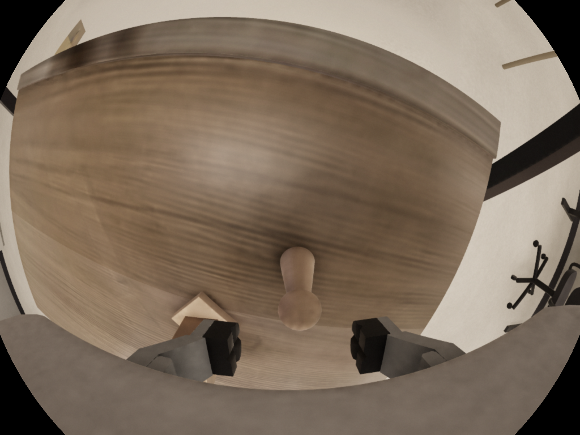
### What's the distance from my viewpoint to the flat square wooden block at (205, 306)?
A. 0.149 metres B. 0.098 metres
A.

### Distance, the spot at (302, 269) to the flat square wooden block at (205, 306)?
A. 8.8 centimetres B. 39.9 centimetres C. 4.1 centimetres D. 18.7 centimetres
A.

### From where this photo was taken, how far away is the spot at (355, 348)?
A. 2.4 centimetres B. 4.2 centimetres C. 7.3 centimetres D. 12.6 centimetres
C.

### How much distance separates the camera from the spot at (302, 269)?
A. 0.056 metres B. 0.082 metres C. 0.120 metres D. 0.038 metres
C.

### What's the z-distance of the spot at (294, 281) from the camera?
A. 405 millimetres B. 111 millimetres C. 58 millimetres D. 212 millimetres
B.

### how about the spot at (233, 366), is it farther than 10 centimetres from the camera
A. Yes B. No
B.

